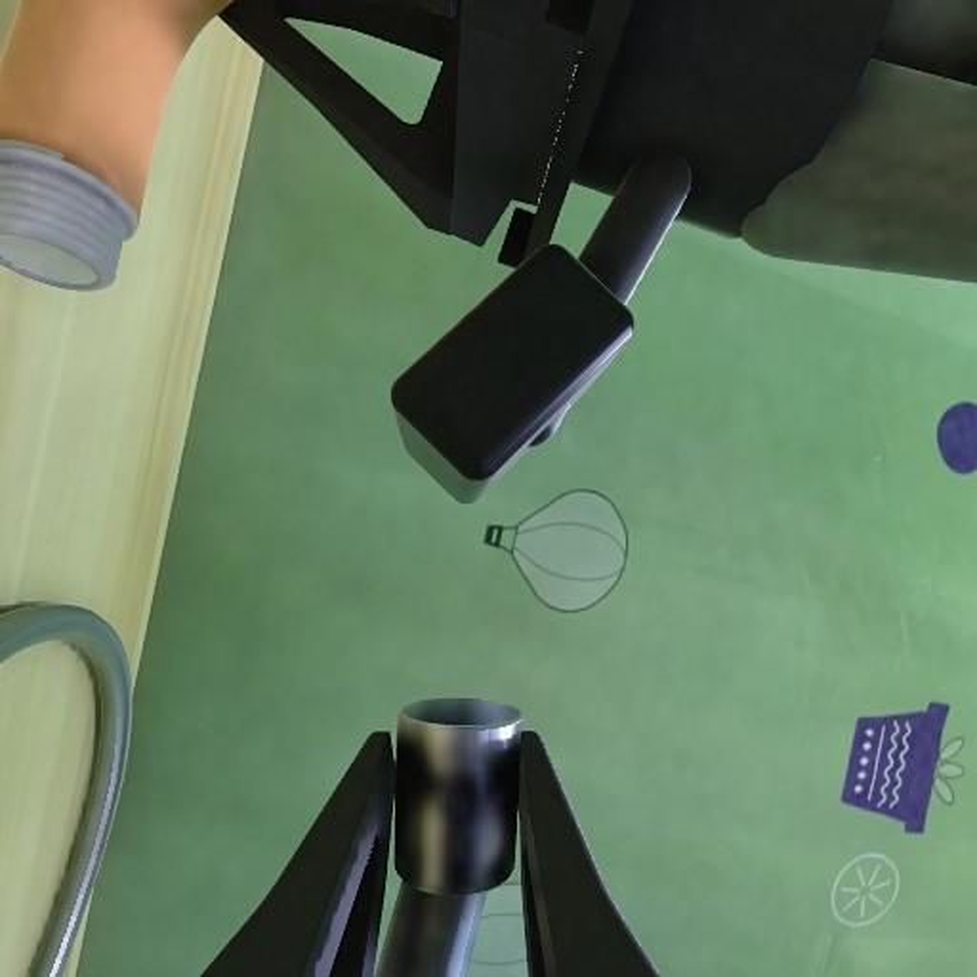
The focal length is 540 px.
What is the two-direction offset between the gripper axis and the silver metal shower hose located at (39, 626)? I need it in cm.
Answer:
Left: 16.2 centimeters / down: 5.4 centimeters.
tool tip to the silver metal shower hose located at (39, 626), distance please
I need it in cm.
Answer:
About 19.1 centimeters.
